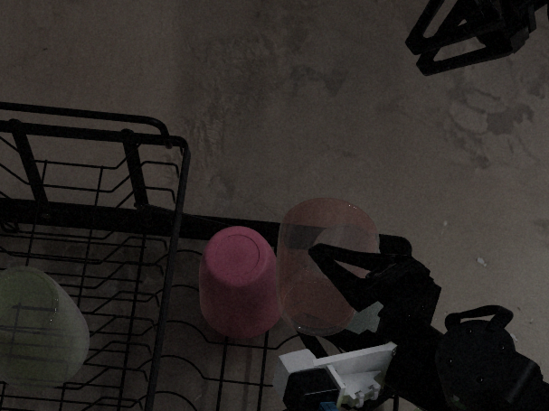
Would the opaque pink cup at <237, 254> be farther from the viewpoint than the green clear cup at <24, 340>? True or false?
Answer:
true
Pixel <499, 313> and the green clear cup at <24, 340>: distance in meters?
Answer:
approx 0.36 meters
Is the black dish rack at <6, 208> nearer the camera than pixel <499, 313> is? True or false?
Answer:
false
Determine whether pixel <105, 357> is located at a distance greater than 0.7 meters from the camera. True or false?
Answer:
true
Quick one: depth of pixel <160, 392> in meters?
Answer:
It's about 1.58 meters away.
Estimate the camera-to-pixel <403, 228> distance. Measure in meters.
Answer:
The camera is 1.67 meters from pixel <403, 228>.
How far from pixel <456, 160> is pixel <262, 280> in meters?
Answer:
That's roughly 0.28 meters.
